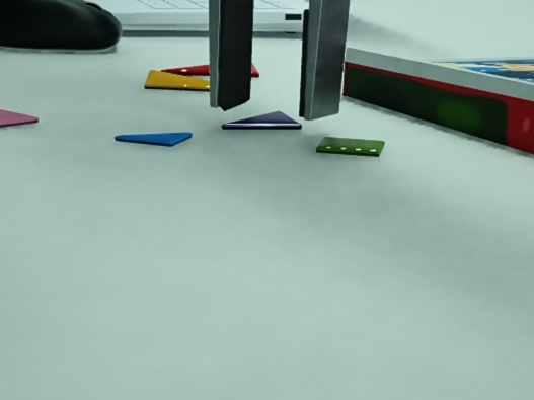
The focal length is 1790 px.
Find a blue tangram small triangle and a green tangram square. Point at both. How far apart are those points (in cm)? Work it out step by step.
Blue tangram small triangle: pixel (170, 138), depth ≈ 82.8 cm
Green tangram square: pixel (344, 147), depth ≈ 82.9 cm
Offset across the image ≈ 8.0 cm
Depth offset = 82.9 − 82.8 = 0.1 cm
Straight-line distance = √(offset across the image² + depth offset²) = √(8.0² + 0.1²) = 8.0 cm
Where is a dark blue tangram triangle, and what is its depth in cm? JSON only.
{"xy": [260, 123], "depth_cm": 88.1}
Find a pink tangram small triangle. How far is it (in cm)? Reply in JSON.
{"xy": [15, 120], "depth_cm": 85.6}
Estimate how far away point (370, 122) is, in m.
0.922
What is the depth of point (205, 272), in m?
0.608
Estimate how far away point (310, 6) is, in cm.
84.4
